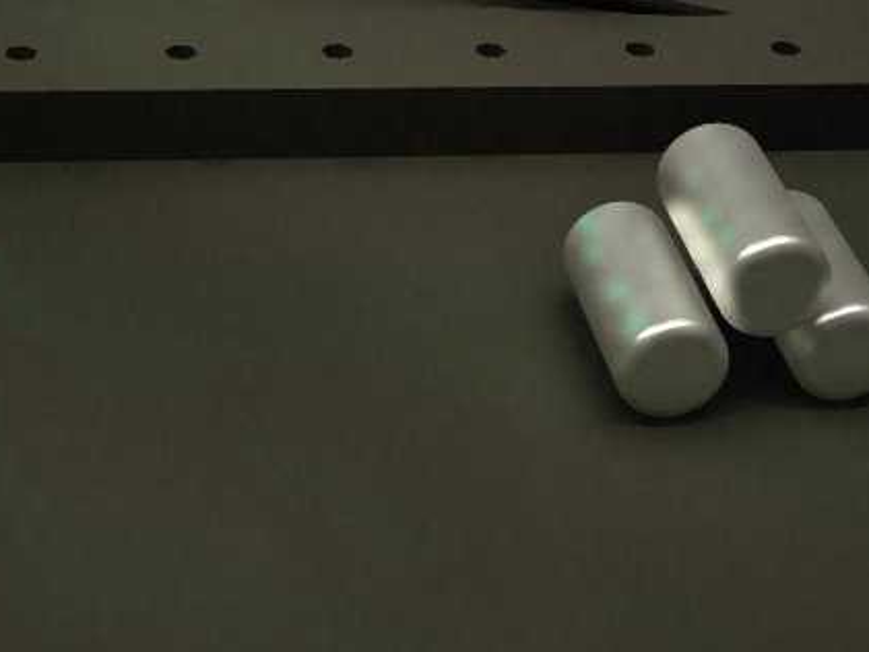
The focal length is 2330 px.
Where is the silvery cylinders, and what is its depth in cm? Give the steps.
Pixel: (770, 234)
Opposite edges: (690, 130), (859, 395)
Apparent size = √((859 - 690)² + (395 - 130)²) = 314 px
Real size ≈ 4.5 cm
Depth = focal length · real size / apparent size = 2330 · 4.5 / 314 = 33.4 cm
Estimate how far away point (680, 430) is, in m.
0.32
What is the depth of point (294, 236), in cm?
35.5
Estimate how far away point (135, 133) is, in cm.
36.7
